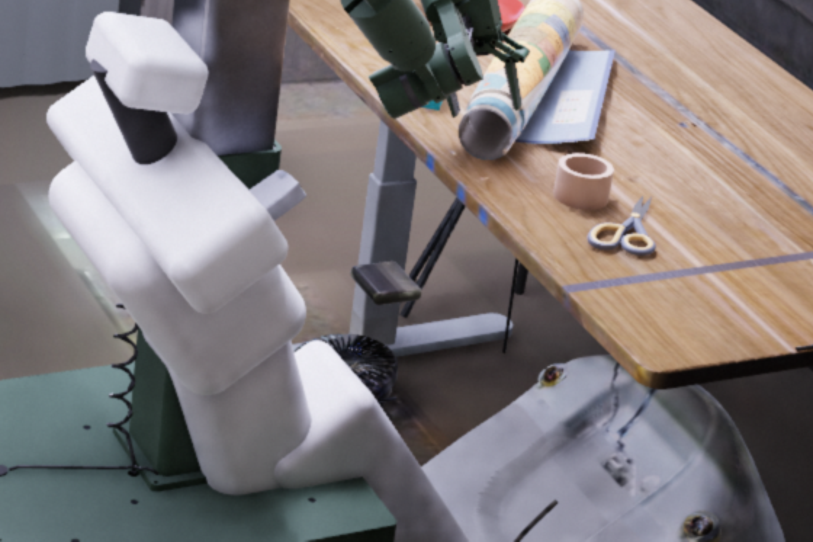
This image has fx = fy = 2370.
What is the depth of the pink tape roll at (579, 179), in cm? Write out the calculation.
Real size ≈ 7.8 cm
Edge pixels: (556, 177), (610, 186)
Apparent size = √((610 - 556)² + (186 - 177)²) = 55 px
Depth = focal length · real size / apparent size = 2370 · 7.8 / 55 = 336.1 cm
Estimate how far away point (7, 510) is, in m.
3.430
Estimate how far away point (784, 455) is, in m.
4.500
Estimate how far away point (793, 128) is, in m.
3.700
